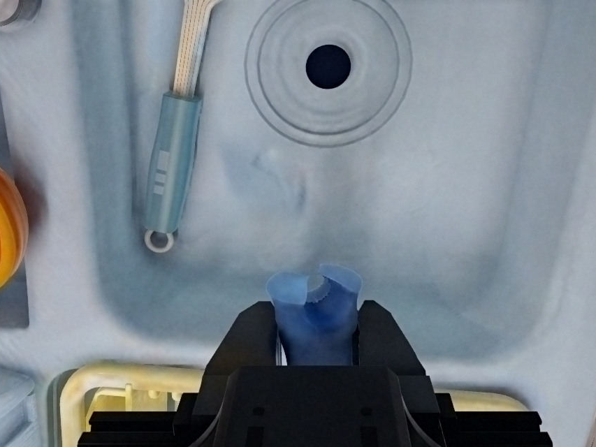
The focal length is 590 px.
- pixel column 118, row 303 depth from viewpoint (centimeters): 23.0
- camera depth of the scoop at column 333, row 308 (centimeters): 15.2
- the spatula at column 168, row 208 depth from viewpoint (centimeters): 25.0
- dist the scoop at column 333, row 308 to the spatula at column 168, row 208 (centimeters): 12.0
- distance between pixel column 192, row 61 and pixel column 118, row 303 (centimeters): 9.9
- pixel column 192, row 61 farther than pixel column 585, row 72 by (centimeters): 3.7
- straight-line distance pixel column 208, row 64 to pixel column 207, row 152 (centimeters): 3.7
